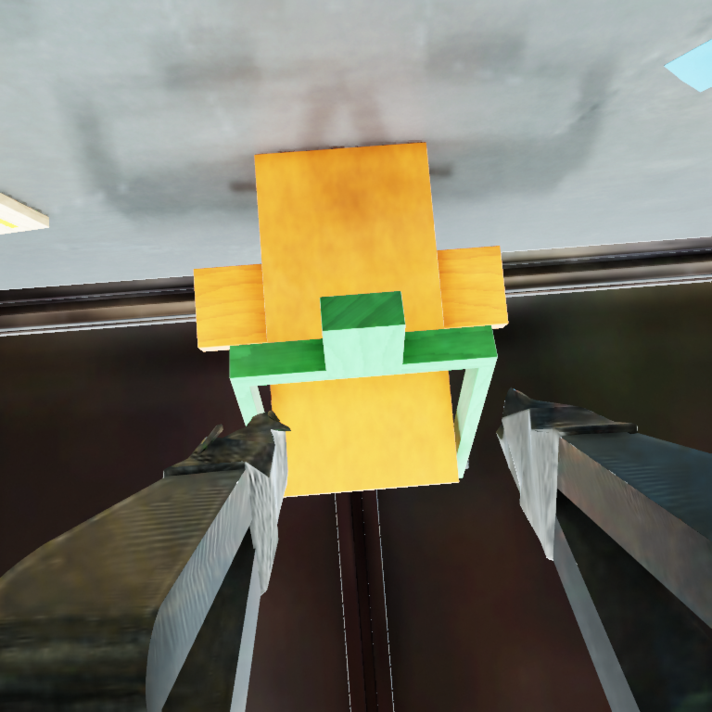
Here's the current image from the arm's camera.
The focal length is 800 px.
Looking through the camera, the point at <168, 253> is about three hundred forty-four millimetres away.
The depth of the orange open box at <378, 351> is one hundred eighty-one millimetres.
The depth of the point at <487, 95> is two hundred thirteen millimetres.
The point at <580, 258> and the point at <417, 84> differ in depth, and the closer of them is the point at <417, 84>.
